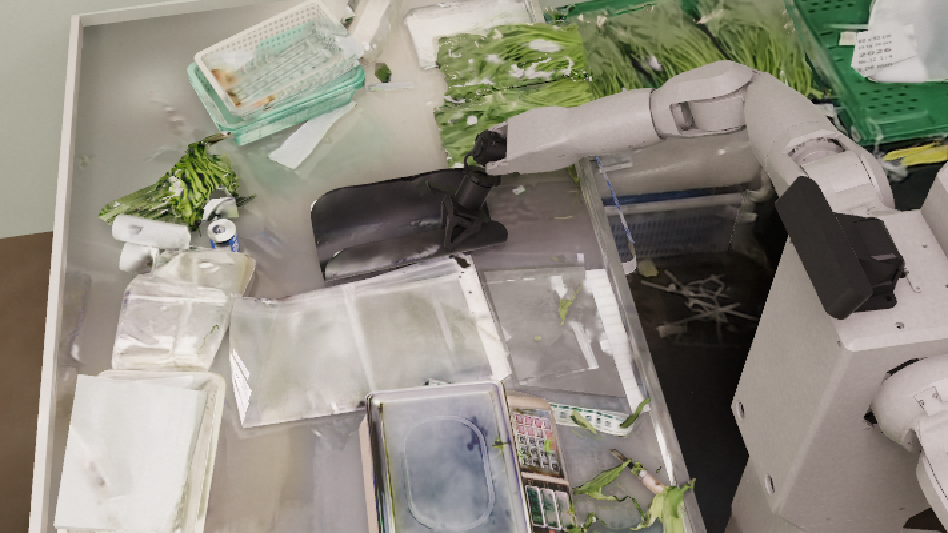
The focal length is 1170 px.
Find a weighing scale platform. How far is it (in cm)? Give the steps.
Pixel: (468, 493)
Opposite edges: (373, 484), (521, 468)
Size in the image = √((521 - 373)² + (484 - 468)²) = 149 px
True size ≈ 24.8 cm
Distance from the camera = focal length · true size / size in the image = 1170 · 24.8 / 149 = 194.7 cm
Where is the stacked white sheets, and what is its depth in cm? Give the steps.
Pixel: (142, 433)
Opposite edges: (65, 451), (197, 473)
Size in the image = √((197 - 65)² + (473 - 451)²) = 134 px
True size ≈ 23.7 cm
Distance from the camera = focal length · true size / size in the image = 1170 · 23.7 / 134 = 206.9 cm
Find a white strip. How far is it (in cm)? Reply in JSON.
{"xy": [620, 357], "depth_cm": 220.5}
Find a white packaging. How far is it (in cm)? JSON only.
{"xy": [942, 8], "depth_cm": 286.2}
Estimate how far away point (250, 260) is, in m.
2.384
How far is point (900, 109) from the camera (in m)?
2.739
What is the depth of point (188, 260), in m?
2.387
